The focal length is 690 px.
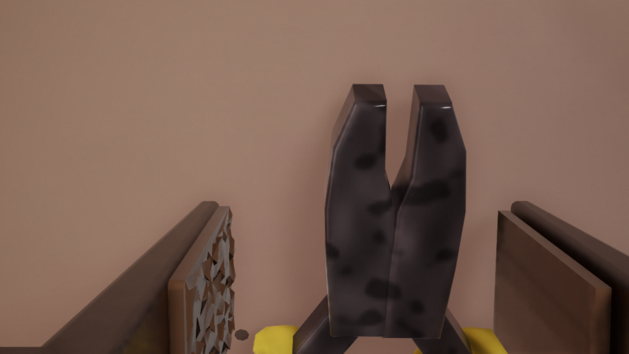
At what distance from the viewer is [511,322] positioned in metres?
0.12

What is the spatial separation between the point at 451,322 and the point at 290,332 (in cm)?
3.5

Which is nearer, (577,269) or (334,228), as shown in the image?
(577,269)

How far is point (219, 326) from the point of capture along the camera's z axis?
11.5 cm

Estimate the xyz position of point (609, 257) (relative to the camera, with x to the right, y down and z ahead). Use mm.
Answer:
(40, 11, 93)

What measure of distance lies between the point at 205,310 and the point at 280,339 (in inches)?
2.08

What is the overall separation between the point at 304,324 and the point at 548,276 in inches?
2.38

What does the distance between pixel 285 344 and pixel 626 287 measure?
0.08m

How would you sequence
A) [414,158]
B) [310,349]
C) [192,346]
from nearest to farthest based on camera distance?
[192,346] < [414,158] < [310,349]

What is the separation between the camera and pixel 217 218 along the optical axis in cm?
12.0

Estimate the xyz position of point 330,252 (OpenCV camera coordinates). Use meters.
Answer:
(0.003, 0.014, 0.130)

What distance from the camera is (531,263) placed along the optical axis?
0.364ft

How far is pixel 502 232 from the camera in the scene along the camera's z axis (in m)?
0.13

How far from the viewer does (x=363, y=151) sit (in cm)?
11.9

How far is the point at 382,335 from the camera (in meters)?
0.14

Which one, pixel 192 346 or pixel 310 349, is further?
pixel 310 349

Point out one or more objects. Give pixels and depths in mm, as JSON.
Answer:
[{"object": "pliers", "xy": [406, 296], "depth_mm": 134}]

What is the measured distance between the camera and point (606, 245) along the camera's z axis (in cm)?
9.9
